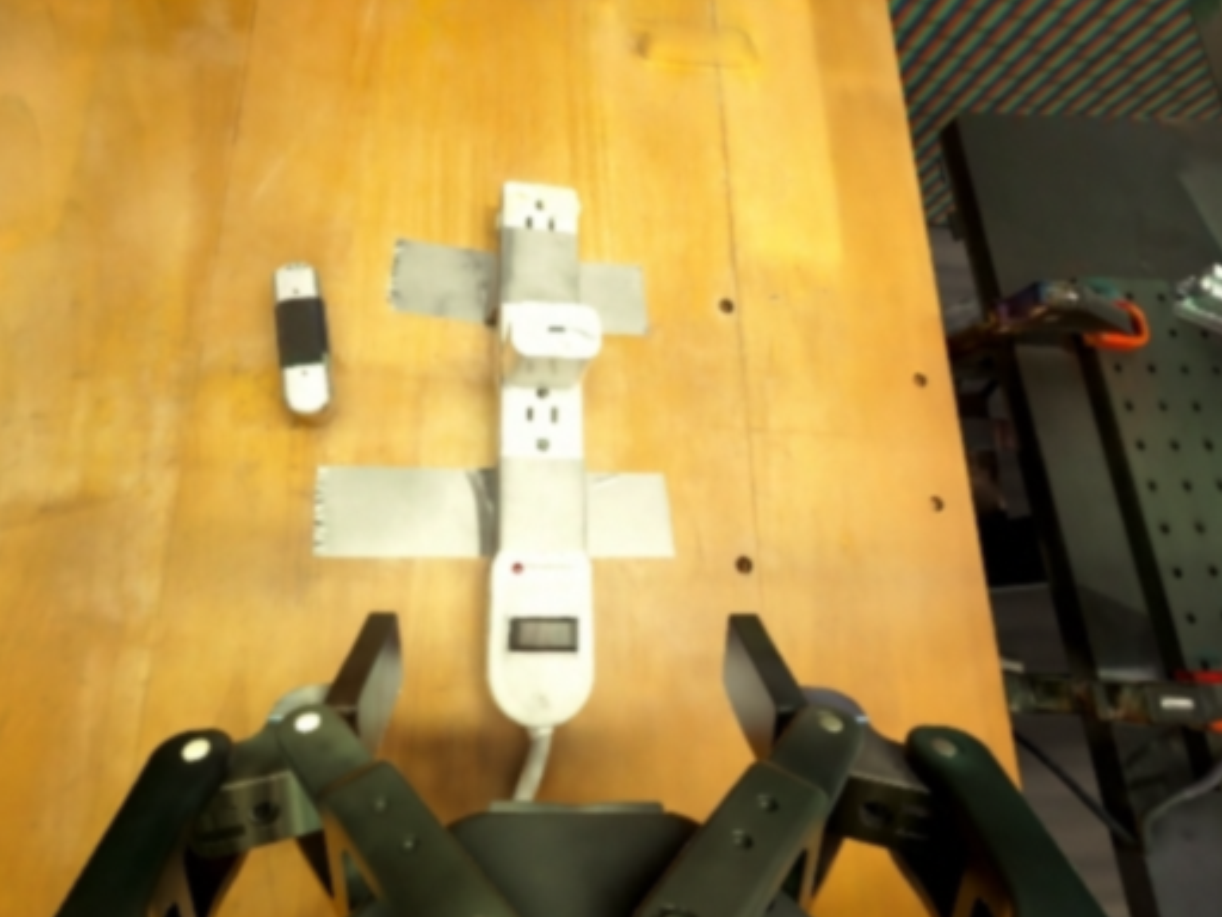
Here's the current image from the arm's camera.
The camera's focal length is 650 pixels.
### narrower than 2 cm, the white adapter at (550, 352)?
no

